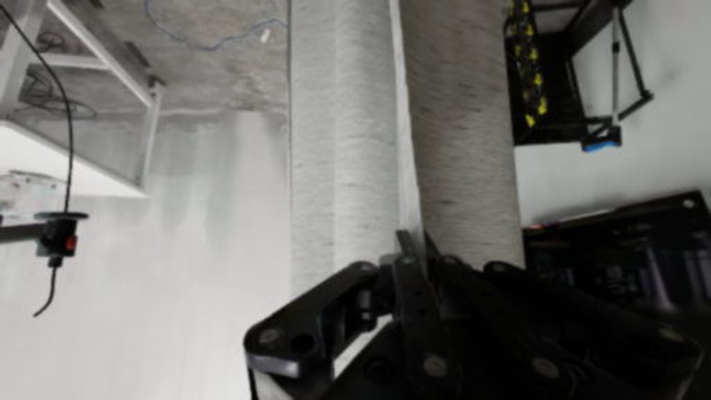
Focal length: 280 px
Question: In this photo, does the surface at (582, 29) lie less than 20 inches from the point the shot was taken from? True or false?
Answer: False

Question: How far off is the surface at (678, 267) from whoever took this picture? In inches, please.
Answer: 37.9 inches

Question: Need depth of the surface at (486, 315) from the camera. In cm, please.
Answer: 8.1 centimeters

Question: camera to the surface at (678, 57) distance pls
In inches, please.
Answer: 39.0 inches

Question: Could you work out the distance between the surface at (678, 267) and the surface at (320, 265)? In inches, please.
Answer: 51.7 inches

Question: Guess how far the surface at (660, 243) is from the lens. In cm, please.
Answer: 101.8 centimeters

